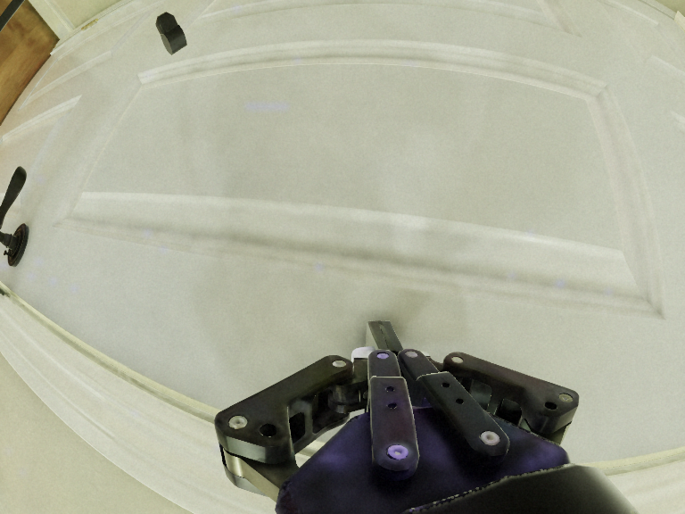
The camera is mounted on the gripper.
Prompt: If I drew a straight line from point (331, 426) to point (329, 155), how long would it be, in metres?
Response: 0.182 metres.

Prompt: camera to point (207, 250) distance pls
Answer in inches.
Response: 8.6 inches.

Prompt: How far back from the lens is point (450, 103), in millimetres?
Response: 227 millimetres.

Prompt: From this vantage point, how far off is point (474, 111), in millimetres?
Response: 221 millimetres.

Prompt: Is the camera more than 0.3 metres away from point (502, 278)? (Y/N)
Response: N.

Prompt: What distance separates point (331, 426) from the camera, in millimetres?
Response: 110 millimetres.

